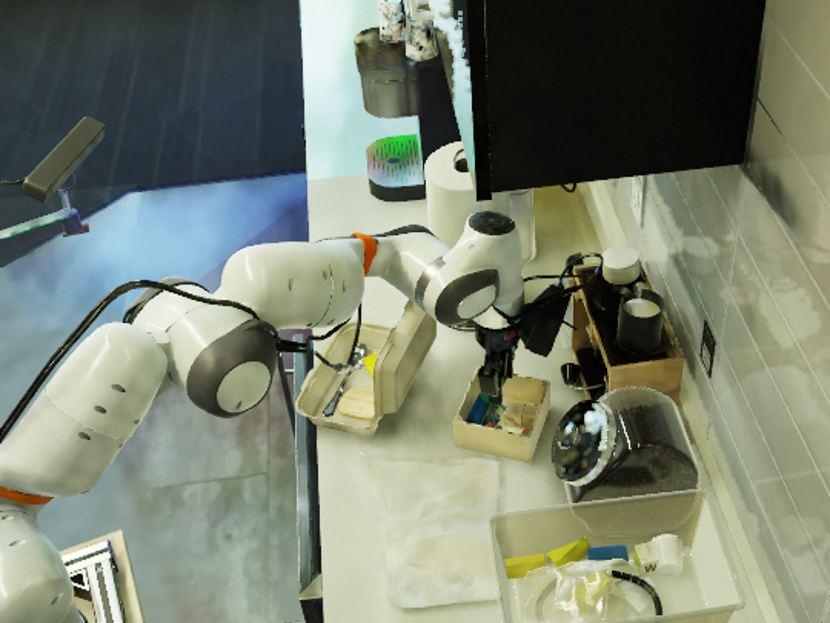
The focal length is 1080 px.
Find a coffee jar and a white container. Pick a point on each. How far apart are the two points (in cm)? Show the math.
Coffee jar: at (643, 459), depth ≈ 154.7 cm
White container: at (670, 553), depth ≈ 157.3 cm
Offset in the image plane ≈ 14.8 cm
Depth offset = 157.3 - 154.7 = 2.6 cm
Straight-line distance = √(offset in the image plane² + depth offset²) = √(14.8² + 2.6²) = 15.0 cm
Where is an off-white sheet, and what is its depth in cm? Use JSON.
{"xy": [423, 517], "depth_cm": 168.7}
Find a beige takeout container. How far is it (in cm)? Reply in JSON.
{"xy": [414, 336], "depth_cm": 175.8}
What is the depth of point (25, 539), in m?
1.19
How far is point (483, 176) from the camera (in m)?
1.30
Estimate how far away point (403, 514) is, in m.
1.69
